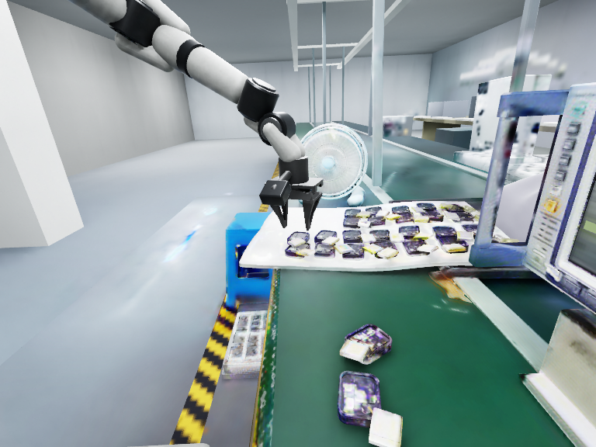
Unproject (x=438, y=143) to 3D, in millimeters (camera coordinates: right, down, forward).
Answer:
(1012, -571, 2060)

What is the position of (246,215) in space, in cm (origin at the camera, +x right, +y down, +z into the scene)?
(-29.7, -4.7, 164.9)

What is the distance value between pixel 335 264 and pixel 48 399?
4.458ft

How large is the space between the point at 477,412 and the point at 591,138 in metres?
0.253

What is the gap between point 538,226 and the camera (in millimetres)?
273

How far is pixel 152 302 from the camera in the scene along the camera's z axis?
168.6 cm

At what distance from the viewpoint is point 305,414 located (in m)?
0.273

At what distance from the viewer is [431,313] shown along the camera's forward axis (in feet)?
1.306

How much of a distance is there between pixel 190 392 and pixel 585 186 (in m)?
1.307

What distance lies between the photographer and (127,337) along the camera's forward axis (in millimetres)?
1421

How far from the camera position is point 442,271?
48.5cm

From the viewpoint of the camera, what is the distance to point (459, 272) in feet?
1.508

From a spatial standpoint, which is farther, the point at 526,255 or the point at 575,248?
the point at 526,255

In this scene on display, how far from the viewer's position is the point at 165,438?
38.19 inches

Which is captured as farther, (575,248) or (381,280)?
(381,280)

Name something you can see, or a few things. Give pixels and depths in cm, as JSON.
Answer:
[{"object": "gray measuring instrument", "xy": [553, 218], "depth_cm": 25.6}, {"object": "dark watch casing", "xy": [296, 241], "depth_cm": 57.0}]

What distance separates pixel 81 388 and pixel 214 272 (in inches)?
36.64

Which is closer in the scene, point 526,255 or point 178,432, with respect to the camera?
point 526,255
